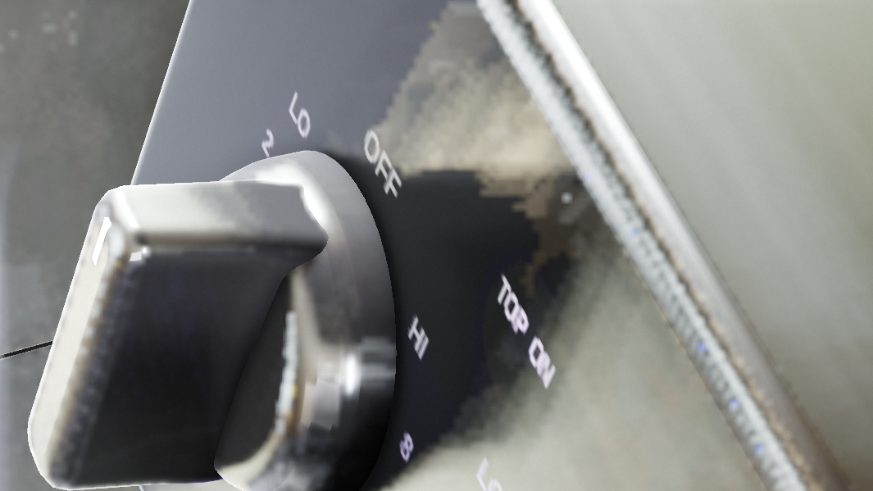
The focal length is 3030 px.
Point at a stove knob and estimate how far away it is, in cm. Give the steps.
Pixel: (254, 329)
Edges: (62, 311), (395, 335)
Span in pixels = sqrt((395 - 62)^2 + (335 - 311)^2) = 334 px
Actual span: about 4.6 cm
Distance = focal length * actual span / span in pixels = 3030 * 4.6 / 334 = 41.7 cm
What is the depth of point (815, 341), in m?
0.35
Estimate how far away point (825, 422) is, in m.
0.34
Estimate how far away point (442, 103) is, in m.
0.40
